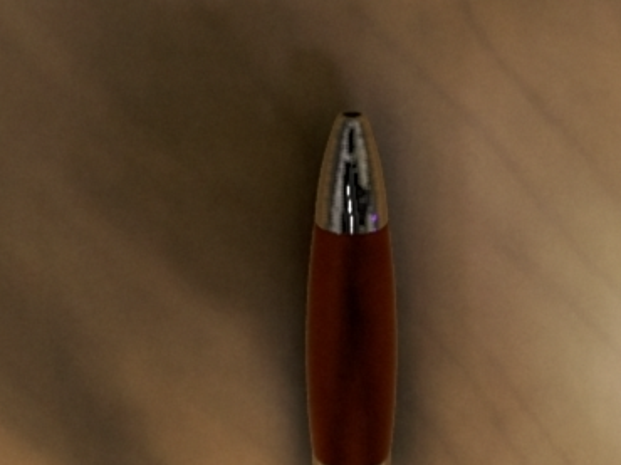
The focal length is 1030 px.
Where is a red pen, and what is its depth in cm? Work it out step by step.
Position in the image: (338, 418)
Endpoints: (309, 416), (393, 416)
Span in the image = 393 - 309 = 84 px
Physical span: about 1.2 cm
Depth = focal length * physical span / span in the image = 1030 * 1.2 / 84 = 14.7 cm
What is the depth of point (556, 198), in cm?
14.9
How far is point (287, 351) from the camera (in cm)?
15.9
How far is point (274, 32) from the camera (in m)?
0.14
